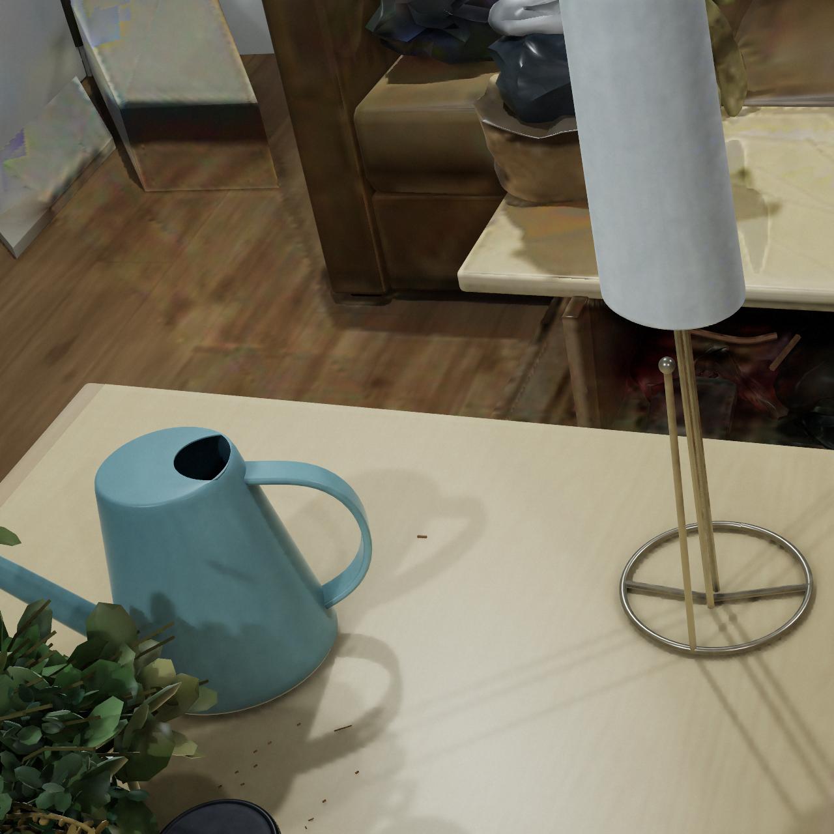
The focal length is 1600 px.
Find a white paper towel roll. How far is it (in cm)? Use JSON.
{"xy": [652, 99], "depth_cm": 83.8}
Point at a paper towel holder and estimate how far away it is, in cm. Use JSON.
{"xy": [705, 527], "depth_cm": 107.7}
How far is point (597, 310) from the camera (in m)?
2.17
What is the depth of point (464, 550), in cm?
119.8
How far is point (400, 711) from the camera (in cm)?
107.8
